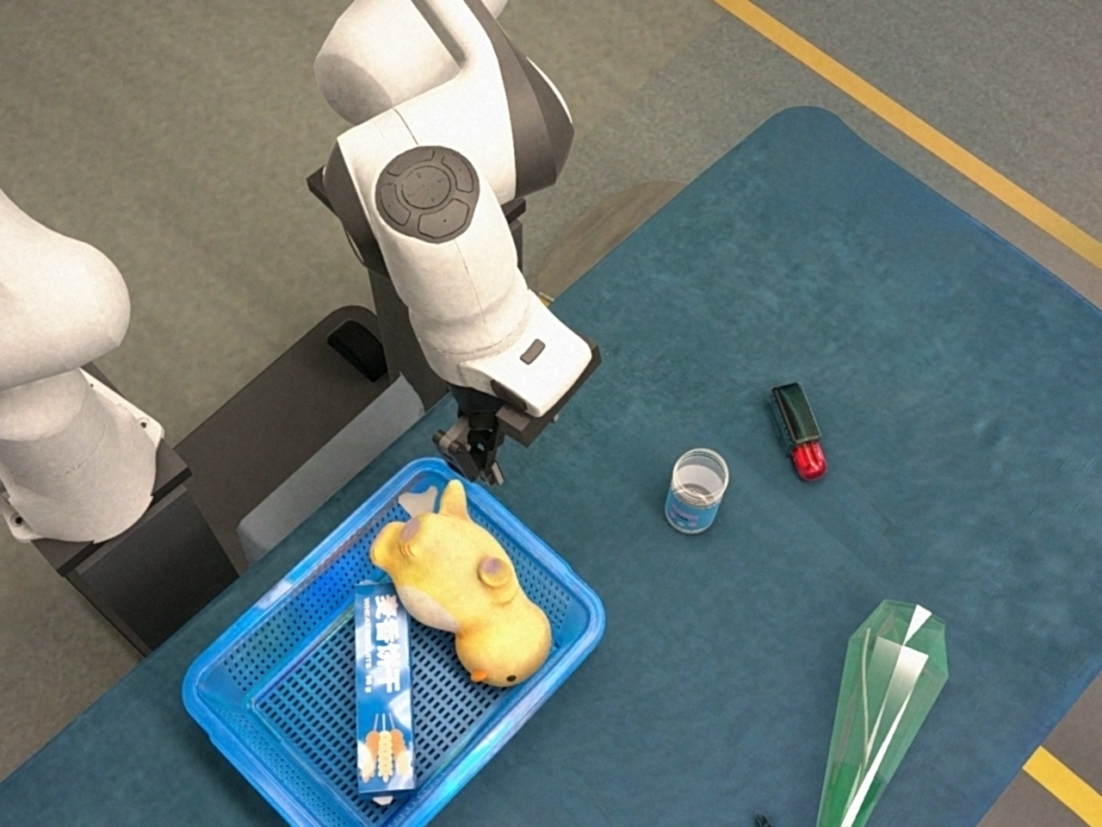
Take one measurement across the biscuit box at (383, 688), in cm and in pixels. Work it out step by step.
Actual span ≈ 21.6 cm
Edges: (380, 581), (388, 803)
Span in the image = √((388 - 380)² + (803 - 581)²) = 222 px
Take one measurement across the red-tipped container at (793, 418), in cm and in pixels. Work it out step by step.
Actual span ≈ 7.1 cm
Edges: (781, 385), (803, 443)
Span in the image = √((803 - 781)² + (443 - 385)²) = 62 px
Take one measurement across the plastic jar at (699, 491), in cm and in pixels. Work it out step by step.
Actual span ≈ 5.4 cm
Edges: (670, 482), (721, 499)
Span in the image = √((721 - 670)² + (499 - 482)²) = 54 px
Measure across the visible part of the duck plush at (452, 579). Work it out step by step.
Actual span ≈ 21.9 cm
Edges: (399, 496), (519, 682)
Span in the image = √((519 - 399)² + (682 - 496)²) = 221 px
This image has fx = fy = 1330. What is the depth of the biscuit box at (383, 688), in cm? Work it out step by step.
Depth = focal length × actual span / span in the image = 1330 × 21.6 / 222 = 129.4 cm
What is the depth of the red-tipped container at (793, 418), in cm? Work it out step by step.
Depth = focal length × actual span / span in the image = 1330 × 7.1 / 62 = 152.3 cm
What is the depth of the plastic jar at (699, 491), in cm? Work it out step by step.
Depth = focal length × actual span / span in the image = 1330 × 5.4 / 54 = 133.0 cm
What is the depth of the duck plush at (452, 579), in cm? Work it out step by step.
Depth = focal length × actual span / span in the image = 1330 × 21.9 / 221 = 131.8 cm
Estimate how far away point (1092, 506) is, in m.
1.447
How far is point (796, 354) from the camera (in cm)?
152.1
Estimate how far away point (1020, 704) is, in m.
1.352
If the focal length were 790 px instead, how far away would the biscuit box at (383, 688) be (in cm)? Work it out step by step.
Depth = focal length × actual span / span in the image = 790 × 21.6 / 222 = 76.9 cm
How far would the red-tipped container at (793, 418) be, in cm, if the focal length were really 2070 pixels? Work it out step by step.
Depth = focal length × actual span / span in the image = 2070 × 7.1 / 62 = 237.0 cm
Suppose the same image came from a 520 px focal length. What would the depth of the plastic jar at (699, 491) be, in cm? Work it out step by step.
Depth = focal length × actual span / span in the image = 520 × 5.4 / 54 = 52.0 cm
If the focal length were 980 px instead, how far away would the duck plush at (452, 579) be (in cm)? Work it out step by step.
Depth = focal length × actual span / span in the image = 980 × 21.9 / 221 = 97.1 cm
